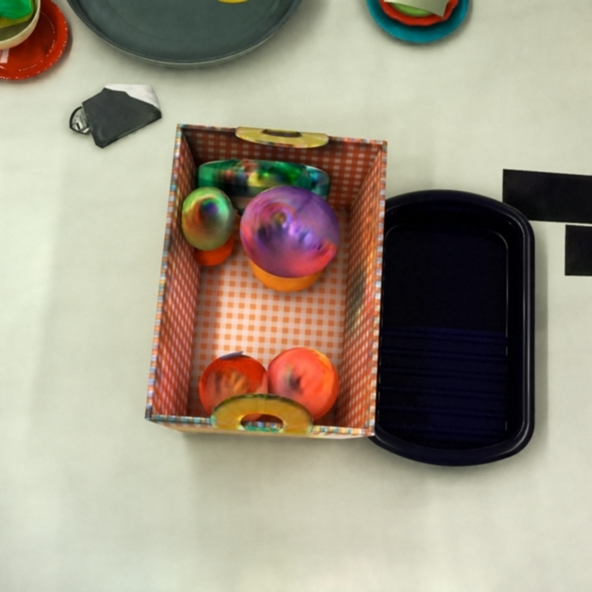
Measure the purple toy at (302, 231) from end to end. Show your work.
Actual size: about 8.2 cm
Edges: (240, 231), (339, 231)
Apparent size = 339 - 240 = 99 px
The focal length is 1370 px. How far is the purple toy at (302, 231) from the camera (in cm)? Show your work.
Distance from the camera = focal length * actual size / apparent size = 1370 * 8.2 / 99 = 113.5 cm
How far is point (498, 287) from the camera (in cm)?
123.5
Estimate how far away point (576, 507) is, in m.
1.171
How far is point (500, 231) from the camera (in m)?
1.249
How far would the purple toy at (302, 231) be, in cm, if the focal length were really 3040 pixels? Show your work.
Distance from the camera = focal length * actual size / apparent size = 3040 * 8.2 / 99 = 251.8 cm
